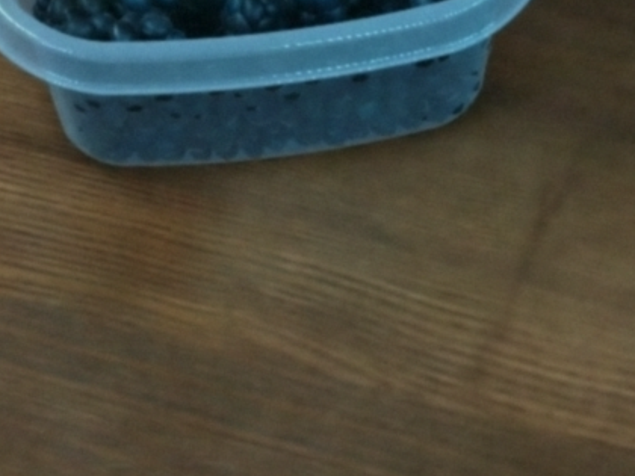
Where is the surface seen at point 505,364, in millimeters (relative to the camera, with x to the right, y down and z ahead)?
(53, 36, 788)

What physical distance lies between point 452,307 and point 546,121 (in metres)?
0.073

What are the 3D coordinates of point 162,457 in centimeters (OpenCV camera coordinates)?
(-4.3, 6.1, 77.5)

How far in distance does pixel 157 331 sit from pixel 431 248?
0.274 ft

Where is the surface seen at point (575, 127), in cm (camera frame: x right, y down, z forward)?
(7.8, -3.3, 83.6)

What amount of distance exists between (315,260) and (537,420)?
8.4 cm

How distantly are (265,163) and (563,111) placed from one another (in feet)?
0.301

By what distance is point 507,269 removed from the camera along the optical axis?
0.807 m

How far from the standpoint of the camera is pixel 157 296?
2.645 ft

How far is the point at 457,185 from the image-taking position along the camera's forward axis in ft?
2.708

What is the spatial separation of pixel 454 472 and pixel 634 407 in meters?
0.055

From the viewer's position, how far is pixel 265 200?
0.825 m

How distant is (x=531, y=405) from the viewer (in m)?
0.780

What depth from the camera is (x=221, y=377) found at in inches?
31.09

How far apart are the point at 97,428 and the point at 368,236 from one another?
0.326 feet

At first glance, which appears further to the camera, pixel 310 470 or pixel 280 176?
pixel 280 176

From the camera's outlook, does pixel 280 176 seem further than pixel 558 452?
Yes

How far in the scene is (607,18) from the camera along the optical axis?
86.0 cm

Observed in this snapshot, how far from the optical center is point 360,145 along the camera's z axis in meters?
0.835

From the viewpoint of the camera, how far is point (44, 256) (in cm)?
81.6
